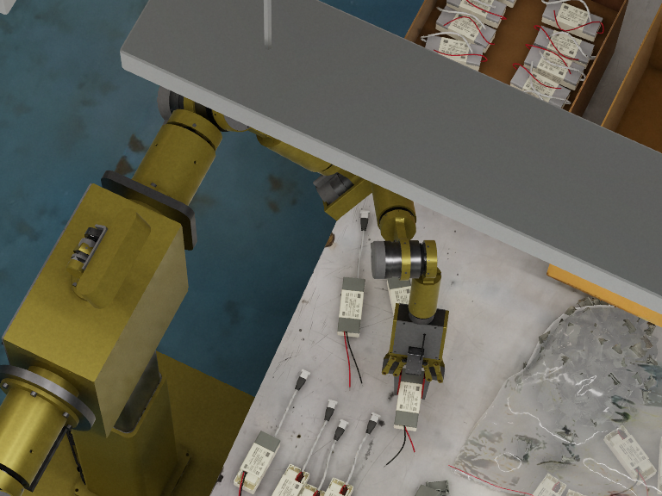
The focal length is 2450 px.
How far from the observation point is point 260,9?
2.434m

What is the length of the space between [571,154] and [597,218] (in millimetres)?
71

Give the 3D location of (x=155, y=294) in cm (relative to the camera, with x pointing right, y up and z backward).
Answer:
(-28.1, -7.4, -392.1)

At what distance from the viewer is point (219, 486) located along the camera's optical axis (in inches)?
169.37

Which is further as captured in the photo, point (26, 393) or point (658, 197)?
point (26, 393)

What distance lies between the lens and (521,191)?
236.5 cm

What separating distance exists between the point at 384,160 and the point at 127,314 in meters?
1.506

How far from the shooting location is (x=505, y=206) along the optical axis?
7.741ft

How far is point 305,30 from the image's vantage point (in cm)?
242.6

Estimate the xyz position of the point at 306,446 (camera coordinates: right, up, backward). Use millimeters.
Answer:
(-44, -352, -4332)

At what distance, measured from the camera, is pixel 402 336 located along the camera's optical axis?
13.596ft

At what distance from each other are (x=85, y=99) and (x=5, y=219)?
33.3cm

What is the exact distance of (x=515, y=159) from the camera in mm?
2378

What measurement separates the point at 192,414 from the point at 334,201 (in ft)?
2.649

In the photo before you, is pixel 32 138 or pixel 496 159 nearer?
pixel 496 159

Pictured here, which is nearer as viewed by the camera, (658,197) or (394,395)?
(658,197)

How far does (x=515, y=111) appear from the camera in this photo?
239.7 cm
